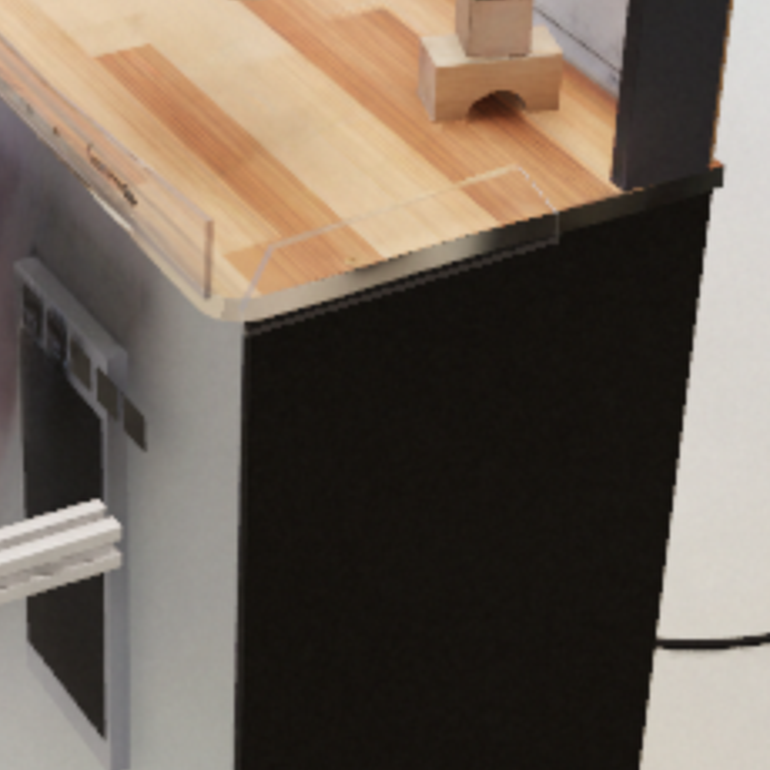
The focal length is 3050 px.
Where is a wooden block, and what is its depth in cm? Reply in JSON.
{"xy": [456, 85], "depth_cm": 139.6}
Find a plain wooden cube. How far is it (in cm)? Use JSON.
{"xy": [483, 15], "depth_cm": 138.1}
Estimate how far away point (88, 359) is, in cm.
145.2
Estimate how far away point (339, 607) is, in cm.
141.8
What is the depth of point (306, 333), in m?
1.315
